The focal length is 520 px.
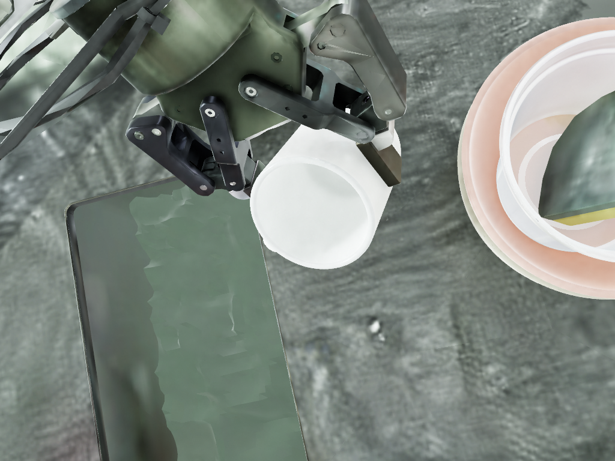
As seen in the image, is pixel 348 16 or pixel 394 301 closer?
pixel 348 16

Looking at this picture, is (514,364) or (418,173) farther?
(418,173)

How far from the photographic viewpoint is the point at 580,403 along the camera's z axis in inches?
13.17

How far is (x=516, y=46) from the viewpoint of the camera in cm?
37.7

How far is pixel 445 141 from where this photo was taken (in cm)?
37.3

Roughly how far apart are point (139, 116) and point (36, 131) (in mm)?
192

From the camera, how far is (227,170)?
0.29m

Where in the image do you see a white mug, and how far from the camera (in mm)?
(294, 195), 327 mm

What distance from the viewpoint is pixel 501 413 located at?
340 mm

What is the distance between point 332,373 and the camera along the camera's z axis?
357 mm

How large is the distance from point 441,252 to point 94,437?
0.917ft

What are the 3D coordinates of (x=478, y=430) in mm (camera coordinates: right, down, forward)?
(112, 131, 340)

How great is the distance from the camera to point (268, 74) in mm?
235

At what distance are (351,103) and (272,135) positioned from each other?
0.436 ft

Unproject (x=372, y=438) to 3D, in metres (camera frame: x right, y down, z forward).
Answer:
(0.043, 0.139, 0.347)

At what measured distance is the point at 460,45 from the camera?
383 mm

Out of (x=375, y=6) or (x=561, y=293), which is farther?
(x=375, y=6)

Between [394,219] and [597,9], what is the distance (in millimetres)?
211
